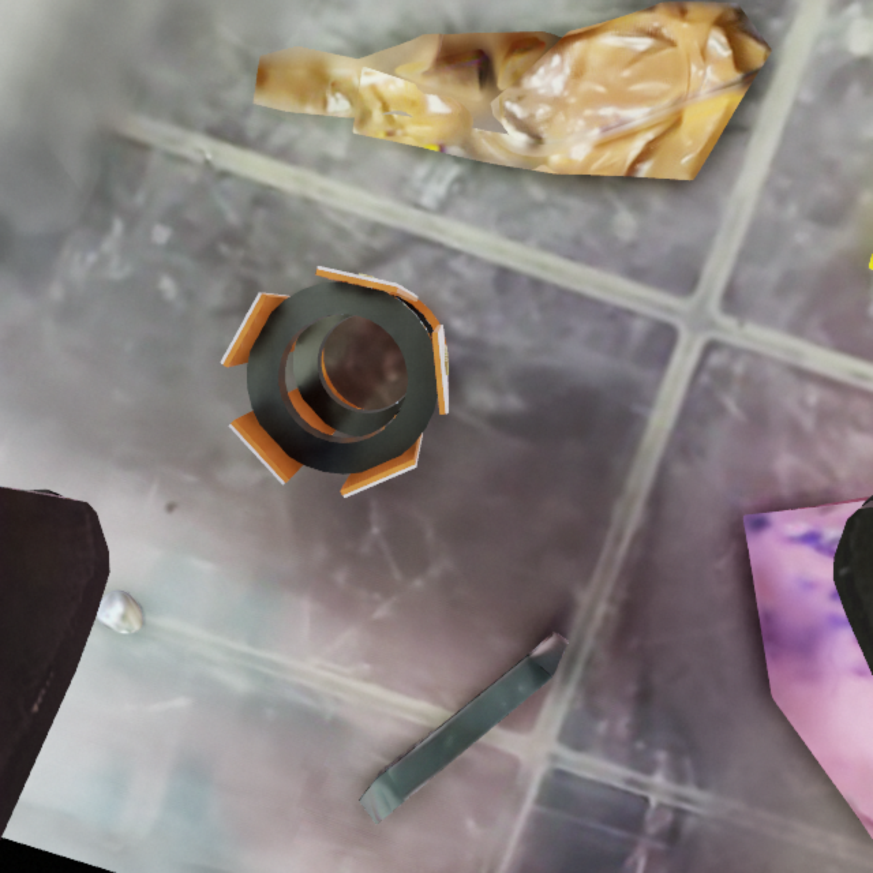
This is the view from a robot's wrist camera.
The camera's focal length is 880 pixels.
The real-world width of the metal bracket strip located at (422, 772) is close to 1.1 cm.
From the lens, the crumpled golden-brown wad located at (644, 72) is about 23.3 cm away.
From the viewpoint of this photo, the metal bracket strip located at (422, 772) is 27.3 cm away.
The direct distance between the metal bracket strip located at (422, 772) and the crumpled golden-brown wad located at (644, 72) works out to 21.3 cm.
